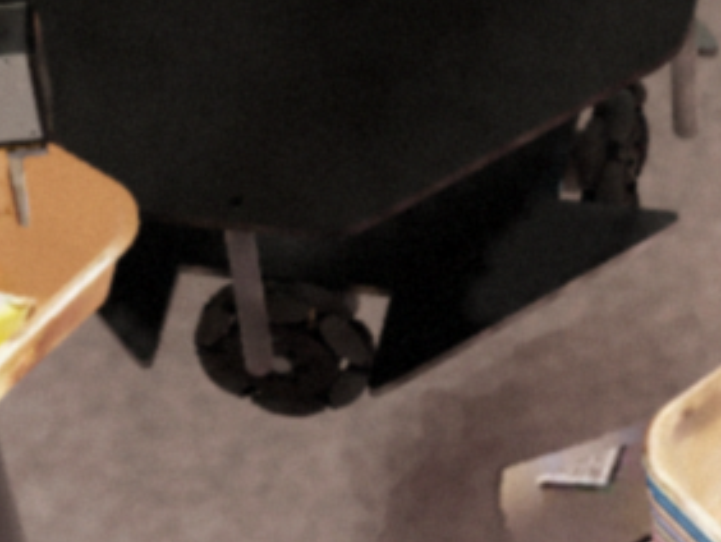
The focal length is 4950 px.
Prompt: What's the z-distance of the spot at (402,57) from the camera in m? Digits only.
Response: 3.55

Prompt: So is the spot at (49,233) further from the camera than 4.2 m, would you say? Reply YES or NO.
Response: NO.

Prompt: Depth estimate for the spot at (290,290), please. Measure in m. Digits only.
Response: 3.65

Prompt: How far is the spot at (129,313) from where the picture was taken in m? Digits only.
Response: 3.66

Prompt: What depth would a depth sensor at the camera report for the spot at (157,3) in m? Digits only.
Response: 3.60

